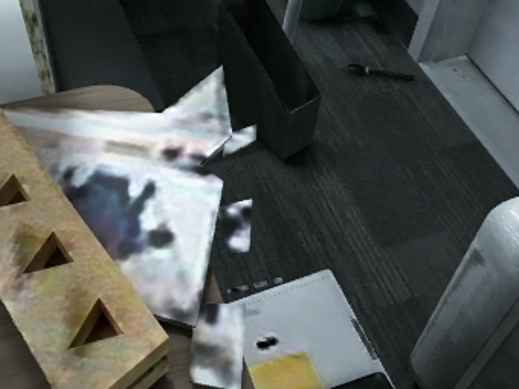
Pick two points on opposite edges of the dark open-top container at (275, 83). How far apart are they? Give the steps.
Physical size ≈ 36.2 cm
Edge pixels: (218, 6), (302, 147)
Apparent size = √((302 − 218)² + (147 − 6)²) = 164 px
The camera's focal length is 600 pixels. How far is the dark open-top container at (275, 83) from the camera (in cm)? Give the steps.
Distance = focal length × physical size ÷ apparent size = 600 × 36.2 ÷ 164 = 132.4 cm
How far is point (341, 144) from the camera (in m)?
1.385
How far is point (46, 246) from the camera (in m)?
0.318
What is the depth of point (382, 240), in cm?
121.7
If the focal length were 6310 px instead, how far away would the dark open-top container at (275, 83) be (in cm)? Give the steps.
Distance = focal length × physical size ÷ apparent size = 6310 × 36.2 ÷ 164 = 1392.8 cm
